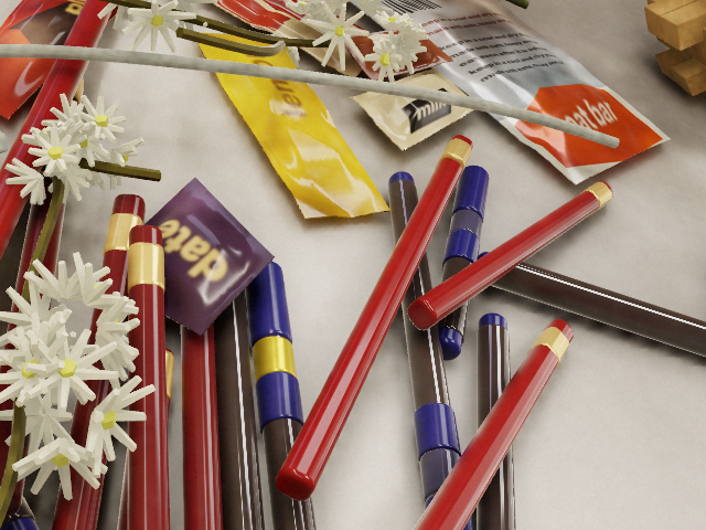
Taking depth into account, what's the distance between the purple packet at [195, 298] and the white flower sprig at [42, 349] in inches? ~2.2 inches
Estimate how far from the lens the red chopstick at [303, 477] is. [inches] ~6.5 inches
Length of the straight line joining the grey green leaf stem at [87, 53] and the dark pen at [246, 495] in inches? ~4.6 inches
Report the depth value at the yellow packet at [282, 122]. [inches] ~10.5 inches
how far away is the grey green leaf stem at [87, 53] from the camera in this shot
[inches] ~9.0 inches
Which one's nearer, the dark pen at [246, 495] or pixel [637, 151]? The dark pen at [246, 495]
How far apart are pixel [207, 299] and pixel [152, 273] in real space, point to point in inches? ~0.5 inches
